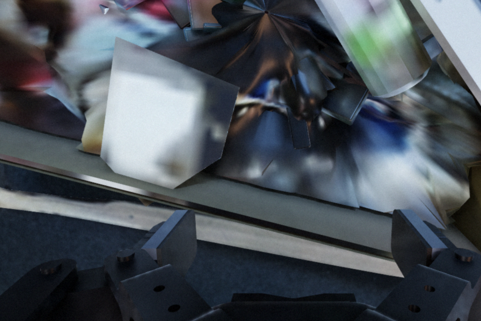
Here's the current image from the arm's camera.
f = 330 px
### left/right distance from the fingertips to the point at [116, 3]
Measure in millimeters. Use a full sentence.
In the left-right direction, the point at [116, 3] is displaced from the claw by 147 mm to the left.

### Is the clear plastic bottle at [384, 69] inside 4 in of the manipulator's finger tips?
No.

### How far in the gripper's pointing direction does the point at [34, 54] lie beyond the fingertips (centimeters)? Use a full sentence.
The point at [34, 54] lies ahead of the gripper tips, along the gripper axis, by 15.2 cm.

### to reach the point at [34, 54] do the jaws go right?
No.

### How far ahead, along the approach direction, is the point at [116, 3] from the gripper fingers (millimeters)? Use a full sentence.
In the pointing direction, the distance still to close between the jaws and the point at [116, 3] is 149 mm.

